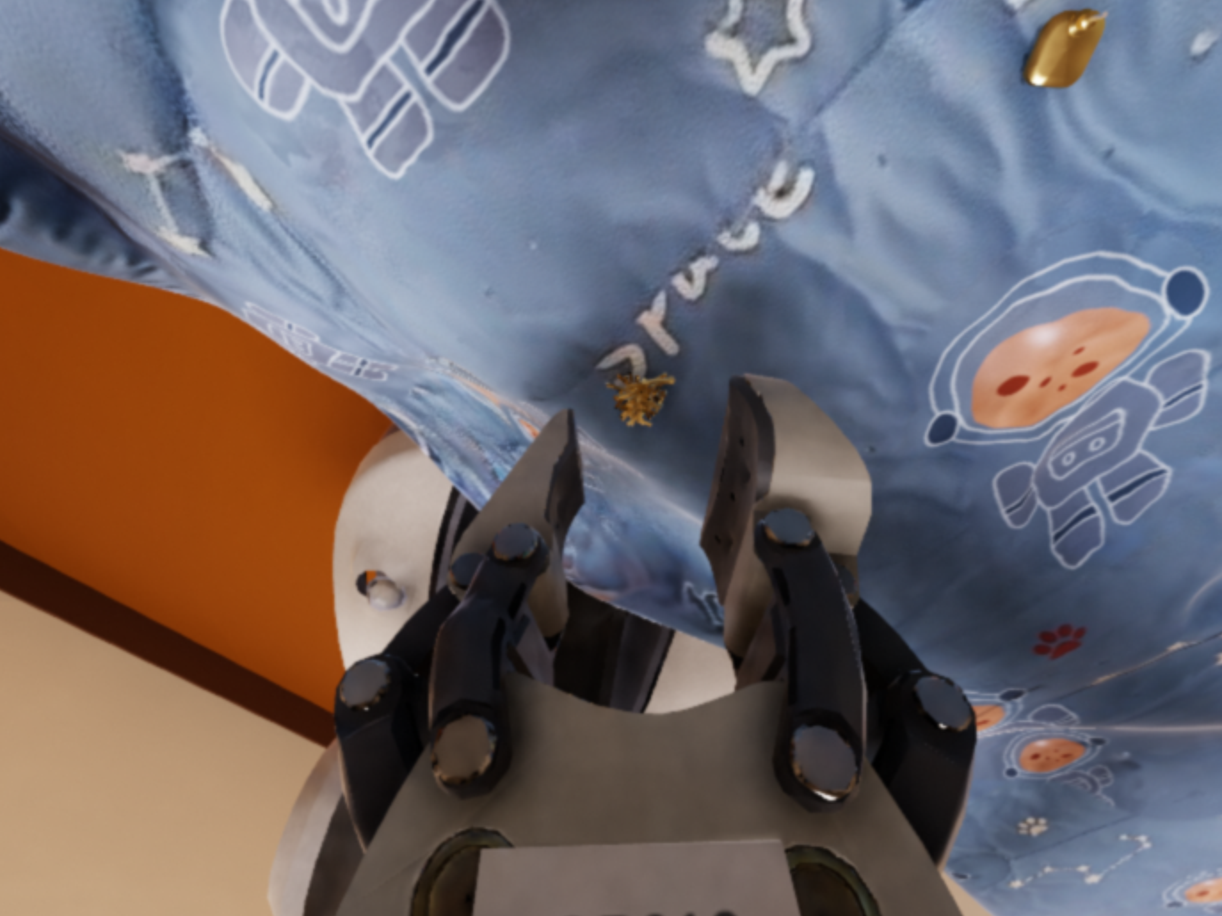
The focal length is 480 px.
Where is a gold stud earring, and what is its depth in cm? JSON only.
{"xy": [1062, 43], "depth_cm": 10.9}
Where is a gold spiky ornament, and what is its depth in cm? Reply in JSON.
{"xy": [632, 393], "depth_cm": 14.8}
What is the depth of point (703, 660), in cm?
63.9
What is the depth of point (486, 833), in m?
0.059
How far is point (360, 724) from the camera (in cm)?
7.5
